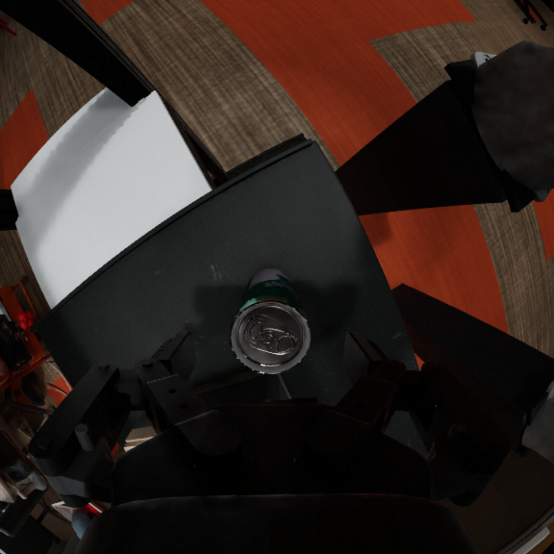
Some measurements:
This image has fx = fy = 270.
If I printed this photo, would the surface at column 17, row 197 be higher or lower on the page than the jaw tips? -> higher
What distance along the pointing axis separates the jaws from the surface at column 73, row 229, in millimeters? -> 152 mm
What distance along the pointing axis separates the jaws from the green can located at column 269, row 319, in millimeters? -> 18 mm
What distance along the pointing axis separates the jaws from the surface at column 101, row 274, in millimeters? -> 148 mm
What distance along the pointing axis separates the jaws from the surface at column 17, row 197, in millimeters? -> 154 mm
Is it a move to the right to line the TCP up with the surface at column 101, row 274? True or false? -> false
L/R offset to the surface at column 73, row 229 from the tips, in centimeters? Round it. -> 26 cm to the left
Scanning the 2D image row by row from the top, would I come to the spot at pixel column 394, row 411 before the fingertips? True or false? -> false
